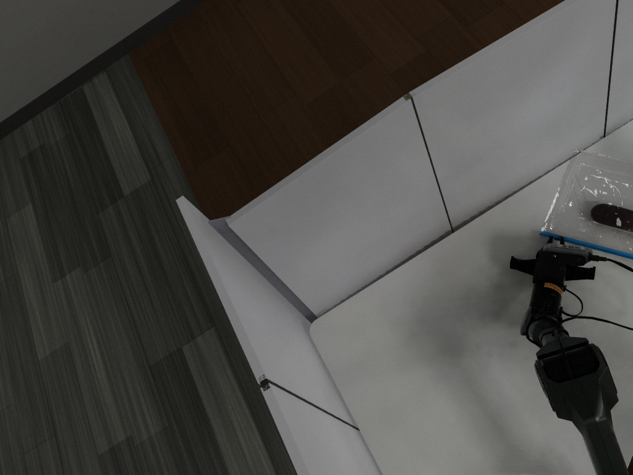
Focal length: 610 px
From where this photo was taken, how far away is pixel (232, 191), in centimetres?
266
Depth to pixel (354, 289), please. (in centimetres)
146
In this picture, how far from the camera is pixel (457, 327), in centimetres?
134
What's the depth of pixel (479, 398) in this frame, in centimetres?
126
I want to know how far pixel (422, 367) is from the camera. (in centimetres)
132
